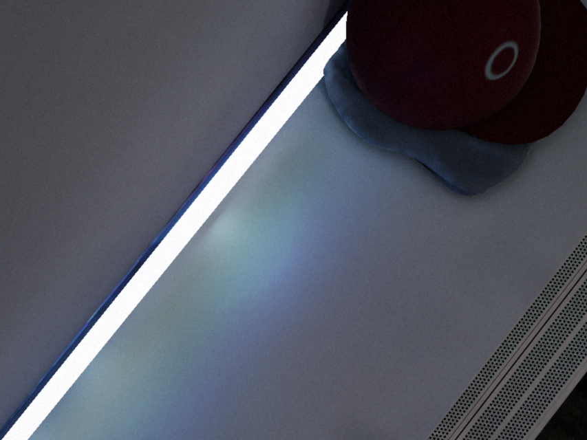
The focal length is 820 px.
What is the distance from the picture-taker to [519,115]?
0.911 m

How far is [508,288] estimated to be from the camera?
2.982ft

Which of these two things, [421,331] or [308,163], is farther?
[308,163]

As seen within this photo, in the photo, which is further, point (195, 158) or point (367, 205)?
point (367, 205)

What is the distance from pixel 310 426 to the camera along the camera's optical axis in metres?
0.914

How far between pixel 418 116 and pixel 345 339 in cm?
26.1

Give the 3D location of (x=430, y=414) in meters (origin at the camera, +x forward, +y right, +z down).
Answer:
(0.895, 0.149, 0.212)

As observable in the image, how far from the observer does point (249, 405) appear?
0.930m

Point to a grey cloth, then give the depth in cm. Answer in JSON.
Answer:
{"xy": [469, 168], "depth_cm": 91.3}

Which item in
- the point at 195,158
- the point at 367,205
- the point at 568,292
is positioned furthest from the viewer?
the point at 568,292

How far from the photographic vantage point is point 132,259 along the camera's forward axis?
36.01 inches

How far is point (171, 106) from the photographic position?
2.514 ft

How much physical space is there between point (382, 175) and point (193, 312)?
272 millimetres

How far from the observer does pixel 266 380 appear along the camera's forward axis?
932 millimetres

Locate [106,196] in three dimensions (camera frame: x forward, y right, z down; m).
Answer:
(0.774, -0.176, -0.022)

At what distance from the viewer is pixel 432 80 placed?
833 mm

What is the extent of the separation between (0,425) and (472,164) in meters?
0.597

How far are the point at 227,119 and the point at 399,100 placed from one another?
0.186 metres
